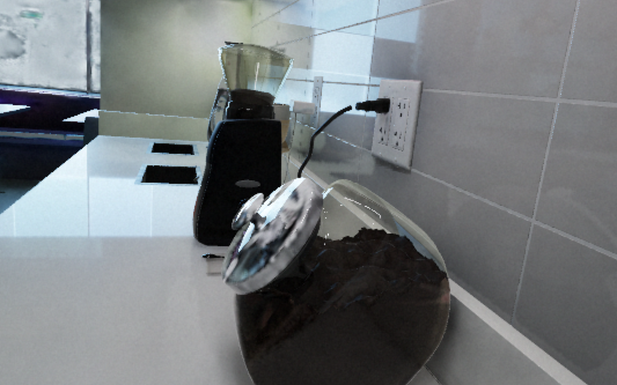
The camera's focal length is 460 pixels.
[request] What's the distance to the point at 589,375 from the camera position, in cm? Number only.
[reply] 33.1
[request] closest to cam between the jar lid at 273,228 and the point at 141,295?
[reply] jar lid at 273,228
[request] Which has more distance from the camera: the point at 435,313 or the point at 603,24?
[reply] point at 435,313
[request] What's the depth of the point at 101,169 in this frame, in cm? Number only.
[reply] 135.0
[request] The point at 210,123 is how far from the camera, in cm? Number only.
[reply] 188.7
